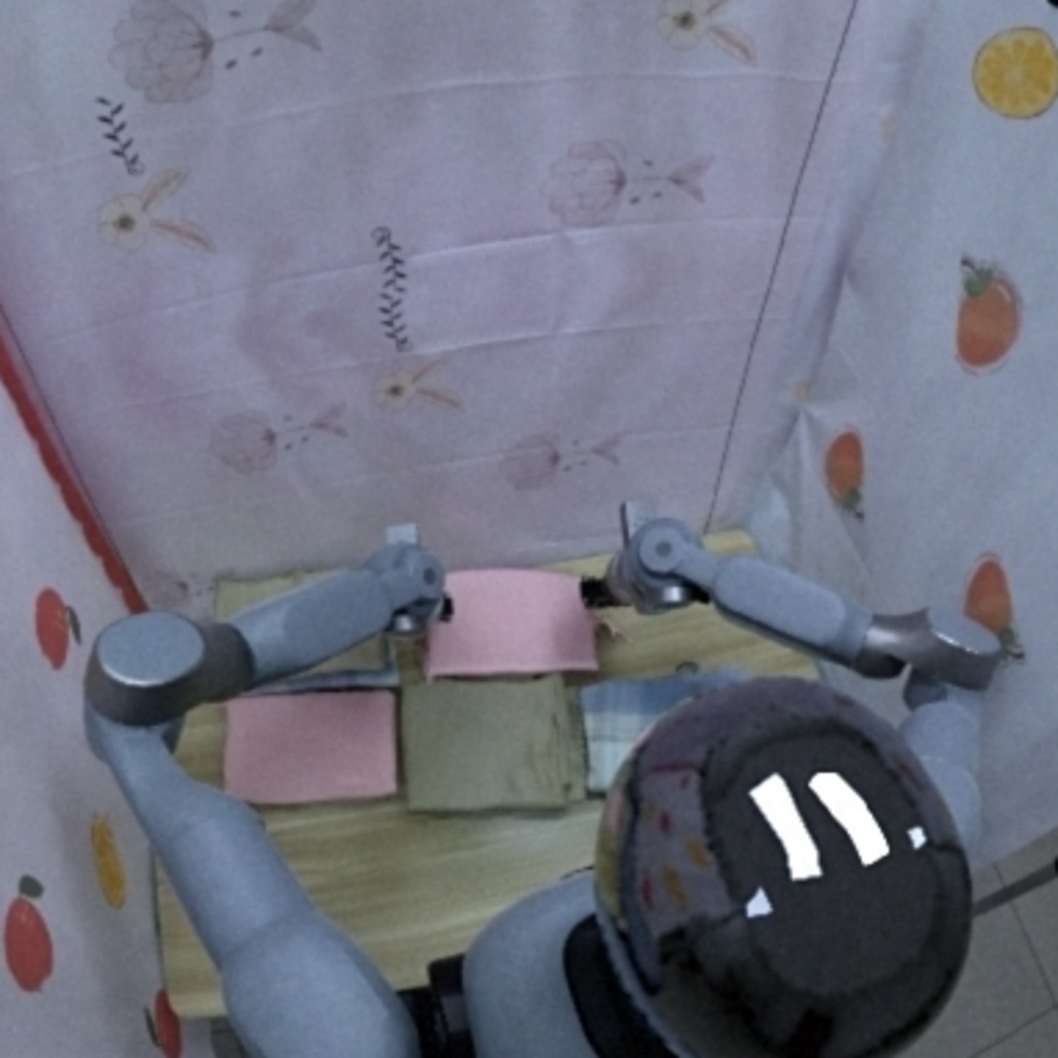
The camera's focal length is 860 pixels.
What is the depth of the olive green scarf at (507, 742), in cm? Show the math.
Real size ≈ 25.6 cm
Edge pixels: (402, 745), (584, 741)
Size in the image = sqrt((584 - 402)^2 + (745 - 741)^2) = 182 px
Distance = focal length * real size / size in the image = 860 * 25.6 / 182 = 121.0 cm
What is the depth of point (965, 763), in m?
0.663
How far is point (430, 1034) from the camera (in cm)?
48.5
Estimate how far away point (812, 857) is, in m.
0.239
